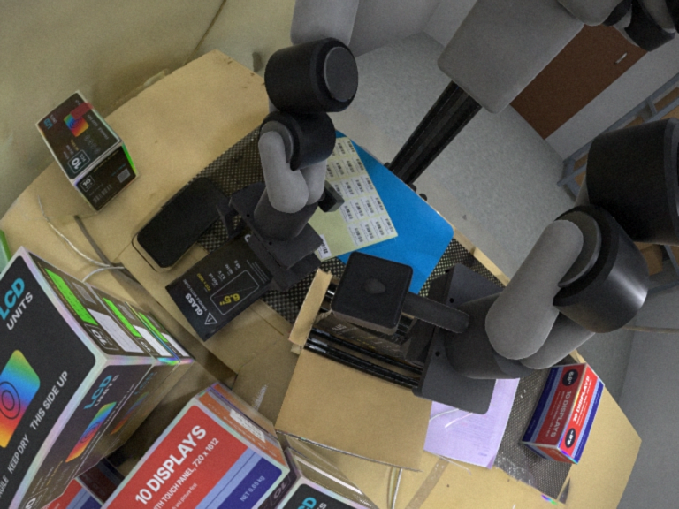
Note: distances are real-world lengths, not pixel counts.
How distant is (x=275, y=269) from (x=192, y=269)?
0.449 ft

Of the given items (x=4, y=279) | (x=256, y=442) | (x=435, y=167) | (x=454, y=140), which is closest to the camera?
(x=4, y=279)

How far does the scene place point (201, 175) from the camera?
0.464 m

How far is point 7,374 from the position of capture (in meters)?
0.096

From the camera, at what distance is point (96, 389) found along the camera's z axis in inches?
4.96

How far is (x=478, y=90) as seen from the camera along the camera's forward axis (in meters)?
0.520

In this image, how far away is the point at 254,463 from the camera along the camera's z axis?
0.202 meters

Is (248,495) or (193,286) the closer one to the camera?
(248,495)

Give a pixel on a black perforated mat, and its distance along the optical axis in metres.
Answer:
(517, 461), 0.450 metres

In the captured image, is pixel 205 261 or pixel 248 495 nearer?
pixel 248 495

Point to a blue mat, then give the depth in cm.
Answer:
(420,224), 54.4 cm

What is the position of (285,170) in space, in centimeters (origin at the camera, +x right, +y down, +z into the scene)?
(-4.7, -7.3, 26.4)

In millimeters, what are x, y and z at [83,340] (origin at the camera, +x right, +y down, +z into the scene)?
(-132, 44, 121)

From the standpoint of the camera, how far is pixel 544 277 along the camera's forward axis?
0.422 feet

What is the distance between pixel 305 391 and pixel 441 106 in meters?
0.730

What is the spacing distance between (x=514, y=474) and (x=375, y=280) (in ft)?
1.889

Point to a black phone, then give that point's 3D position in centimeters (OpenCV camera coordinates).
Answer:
[176, 239], at (-23.5, -2.2, 41.3)

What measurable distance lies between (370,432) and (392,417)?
0.034m

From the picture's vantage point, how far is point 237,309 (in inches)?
15.32

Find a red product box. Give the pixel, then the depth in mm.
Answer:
(553,427), 420 mm

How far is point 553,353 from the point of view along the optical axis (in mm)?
146
